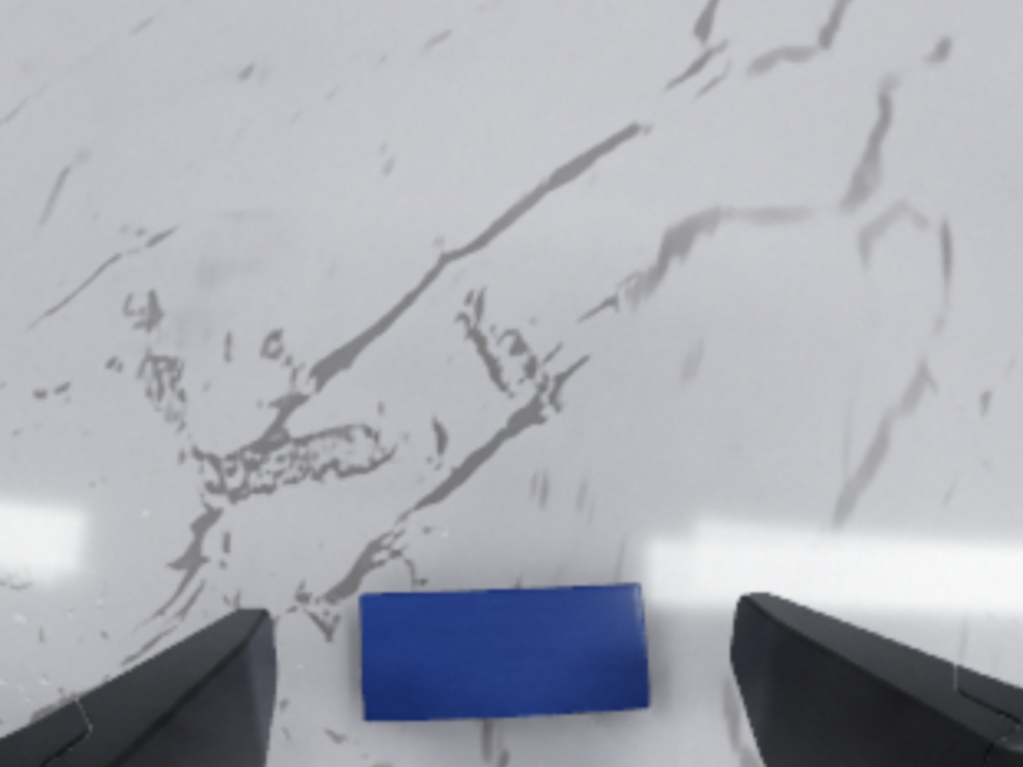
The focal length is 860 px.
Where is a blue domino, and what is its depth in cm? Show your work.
Pixel: (402, 643)
Edge pixels: (361, 658), (647, 647)
Apparent span = sqrt((647 - 361)^2 + (658 - 647)^2) = 286 px
Actual span: about 4.3 cm
Depth = focal length * actual span / apparent span = 860 * 4.3 / 286 = 12.9 cm
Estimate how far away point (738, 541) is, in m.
0.140
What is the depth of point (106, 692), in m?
0.075
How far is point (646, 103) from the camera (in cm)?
16.8
